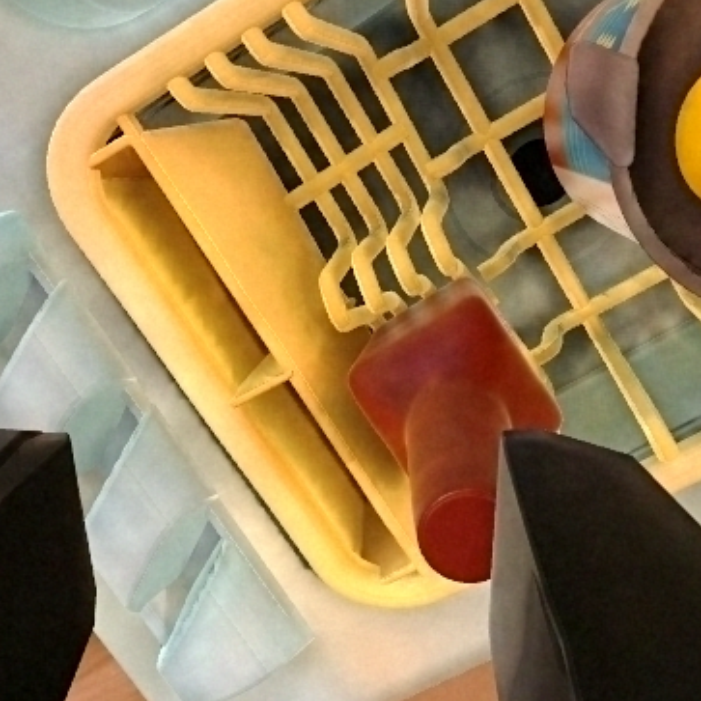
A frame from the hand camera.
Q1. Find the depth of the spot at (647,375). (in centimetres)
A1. 22.3 cm

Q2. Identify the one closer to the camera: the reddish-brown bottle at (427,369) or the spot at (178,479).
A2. the reddish-brown bottle at (427,369)

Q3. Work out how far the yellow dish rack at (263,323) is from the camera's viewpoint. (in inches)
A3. 7.2 in

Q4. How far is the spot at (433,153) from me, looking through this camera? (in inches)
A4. 9.1 in

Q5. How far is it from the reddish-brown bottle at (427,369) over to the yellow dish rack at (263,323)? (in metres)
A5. 0.038 m

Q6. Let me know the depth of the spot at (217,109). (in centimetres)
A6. 18.3 cm

